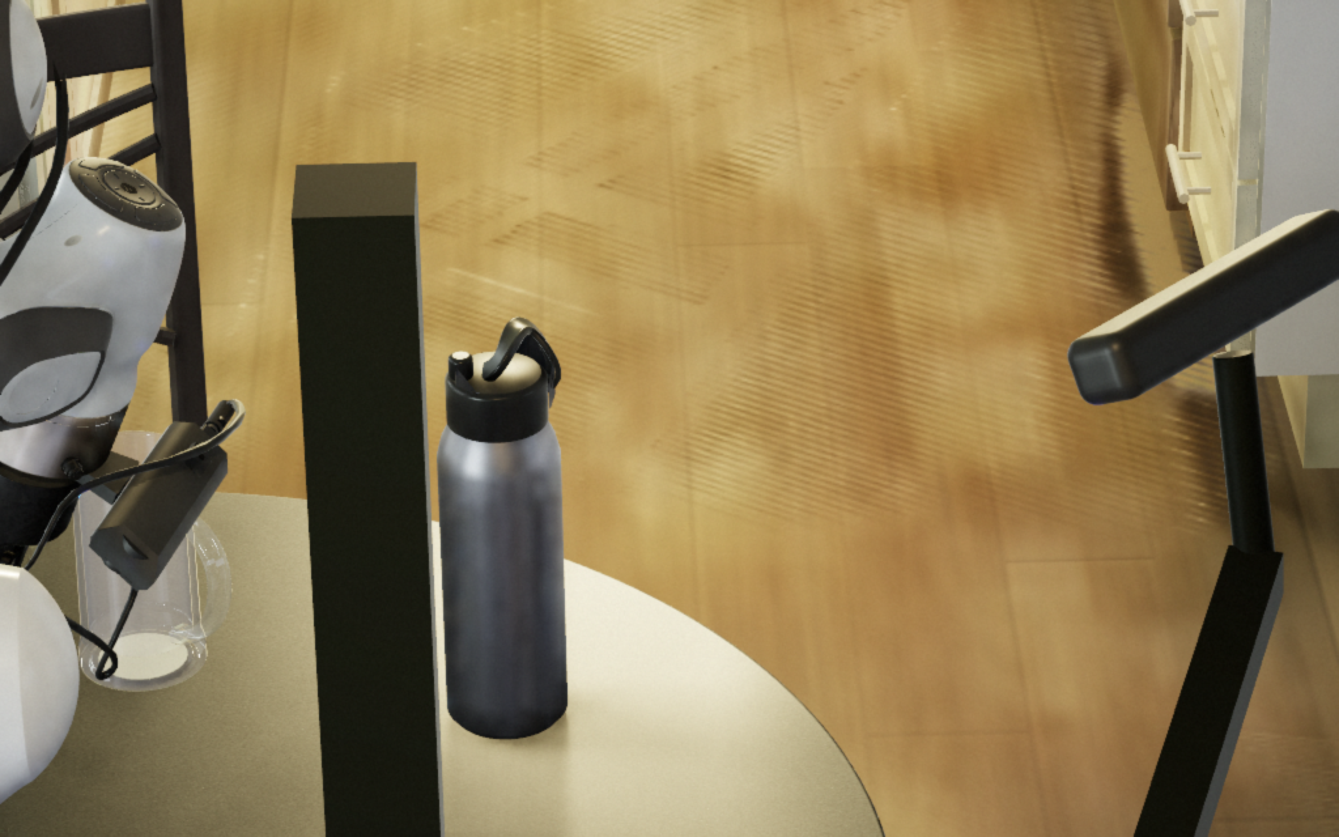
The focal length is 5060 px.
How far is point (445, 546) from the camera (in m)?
3.27
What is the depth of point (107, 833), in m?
3.23
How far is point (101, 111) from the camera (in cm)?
405.5
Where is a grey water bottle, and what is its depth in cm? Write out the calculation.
Location: (501, 644)
Opposite edges: (442, 583), (564, 578)
Size in pixels = sqrt((564 - 442)**2 + (583 - 578)**2) = 122 px
Real size ~ 8.0 cm
Depth = focal length * real size / size in pixels = 5060 * 8.0 / 122 = 331.8 cm
